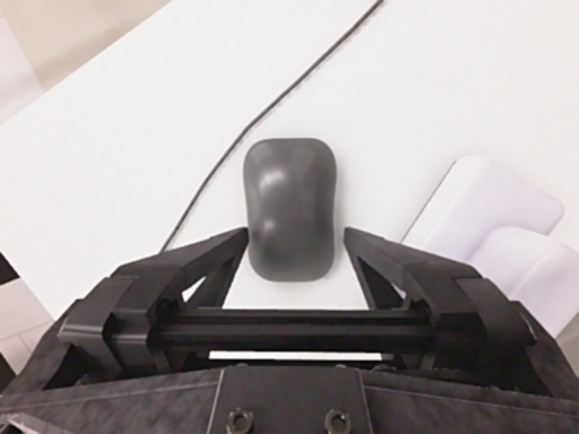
Is it a move to the right to line the TCP up with the mouse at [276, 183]? Return a boolean. Answer: false
Approach-axis distance from fingertips to point [455, 15], please. Answer: Something like 7.7 centimeters.
Please say distance from gripper finger tip until point [439, 163]. Answer: Roughly 11.7 centimeters.
Should the arm shift up or down, in the image from its camera, to be aimed at point [145, 115]? Answer: Nudge it up.
wrist view, fingers at the cable, up or down? Answer: Needs to go up.
